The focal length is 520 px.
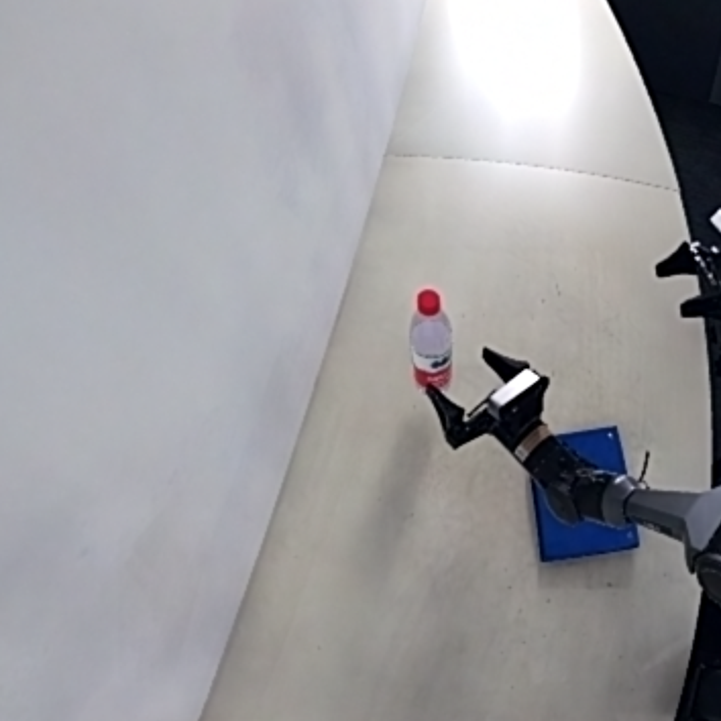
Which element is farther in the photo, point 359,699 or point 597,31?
point 597,31

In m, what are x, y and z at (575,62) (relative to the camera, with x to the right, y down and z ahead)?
(0.685, -0.895, 1.308)

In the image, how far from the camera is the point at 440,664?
0.631 meters

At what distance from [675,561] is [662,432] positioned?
205 mm

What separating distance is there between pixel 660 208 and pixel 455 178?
1.533ft

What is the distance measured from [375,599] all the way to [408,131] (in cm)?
105.2

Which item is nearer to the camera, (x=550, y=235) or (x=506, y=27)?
(x=550, y=235)

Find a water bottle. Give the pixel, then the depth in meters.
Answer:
(424, 359), 0.735 meters

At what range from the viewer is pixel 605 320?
86.9 cm

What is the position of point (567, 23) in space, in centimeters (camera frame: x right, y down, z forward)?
(76.8, -115.6, 144.8)

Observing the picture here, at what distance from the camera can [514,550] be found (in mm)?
700

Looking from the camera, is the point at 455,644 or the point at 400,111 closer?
the point at 455,644

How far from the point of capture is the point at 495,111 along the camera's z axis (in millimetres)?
1211

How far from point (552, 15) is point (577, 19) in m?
0.087

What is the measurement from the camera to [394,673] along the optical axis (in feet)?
2.075

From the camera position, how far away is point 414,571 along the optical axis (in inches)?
27.78

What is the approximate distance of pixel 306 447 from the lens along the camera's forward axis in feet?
2.718

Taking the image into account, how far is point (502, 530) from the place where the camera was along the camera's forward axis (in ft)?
2.357
